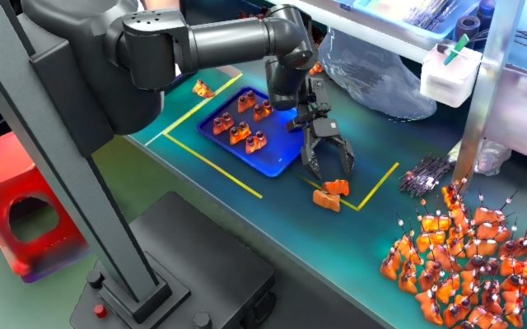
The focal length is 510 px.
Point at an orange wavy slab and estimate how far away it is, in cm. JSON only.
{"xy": [338, 187], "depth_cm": 133.8}
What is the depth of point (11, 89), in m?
0.965
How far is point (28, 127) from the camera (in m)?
1.035
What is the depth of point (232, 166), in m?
1.472
